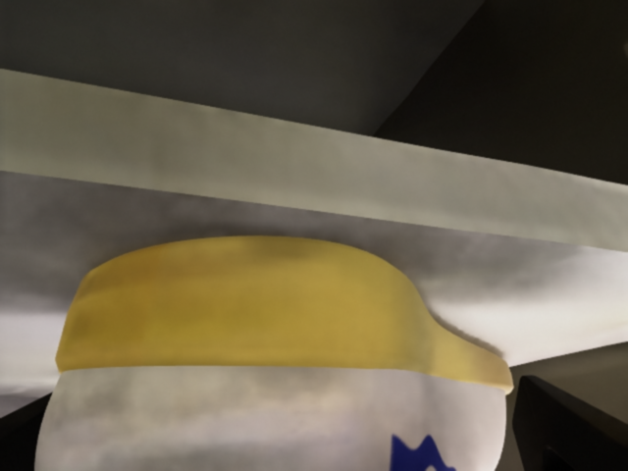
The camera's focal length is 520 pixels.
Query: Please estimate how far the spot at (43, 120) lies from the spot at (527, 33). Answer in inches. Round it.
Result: Approximately 10in.
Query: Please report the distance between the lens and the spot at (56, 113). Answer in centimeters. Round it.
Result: The depth is 7cm.
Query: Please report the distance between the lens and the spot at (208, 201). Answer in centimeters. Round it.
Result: 7cm or so.
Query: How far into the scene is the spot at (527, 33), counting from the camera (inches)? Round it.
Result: It's roughly 10in from the lens.
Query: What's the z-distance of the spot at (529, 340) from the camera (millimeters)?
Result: Estimated at 183mm.
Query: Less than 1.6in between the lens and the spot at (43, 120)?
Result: no
